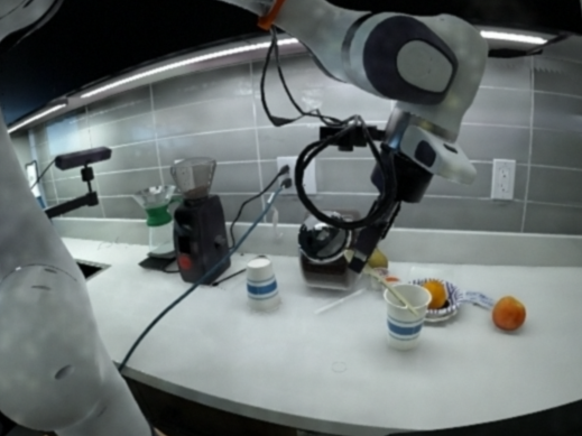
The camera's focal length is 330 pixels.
Can you tell me whether the black coffee grinder at x=208, y=223 or the glass coffee maker at x=153, y=204 is closer to the camera?
=> The black coffee grinder is closer.
Can you tell me whether the spot at pixel x=482, y=47 or the spot at pixel x=371, y=155 is closer to the camera?
=> The spot at pixel x=482, y=47 is closer.
Can you tell me whether the spot at pixel x=1, y=66 or the spot at pixel x=34, y=189 is closer to the camera?
=> The spot at pixel x=1, y=66 is closer.
Can you tell me whether the spot at pixel x=350, y=105 or the spot at pixel x=150, y=52 is closer to the camera?
=> The spot at pixel x=150, y=52 is closer.
Give the depth of the spot at pixel x=444, y=294 relative to the camera.
=> It's 65.9 centimeters away.
